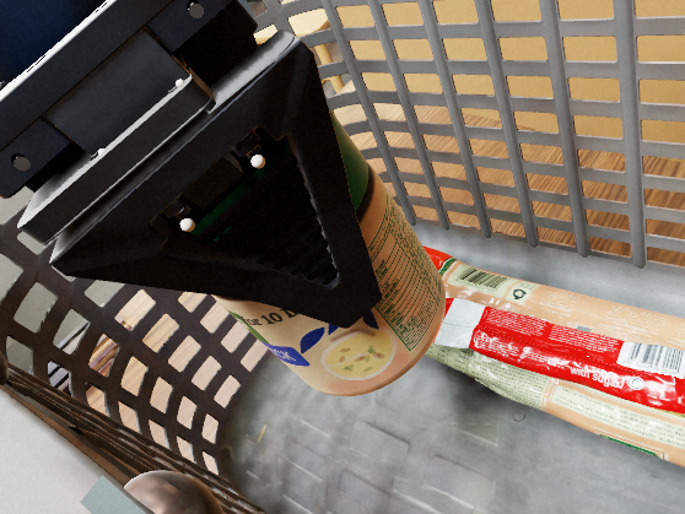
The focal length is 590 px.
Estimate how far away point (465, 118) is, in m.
0.622
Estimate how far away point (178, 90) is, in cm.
11.6
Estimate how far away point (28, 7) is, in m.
0.123
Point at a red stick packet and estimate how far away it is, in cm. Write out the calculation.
Pixel: (544, 341)
Endpoints: (564, 380), (575, 329)
Apparent span = sqrt((575 - 564)^2 + (380 - 329)^2) = 52 px
Real span ≈ 2.9 cm
Depth = focal length * real span / apparent span = 590 * 2.9 / 52 = 32.9 cm
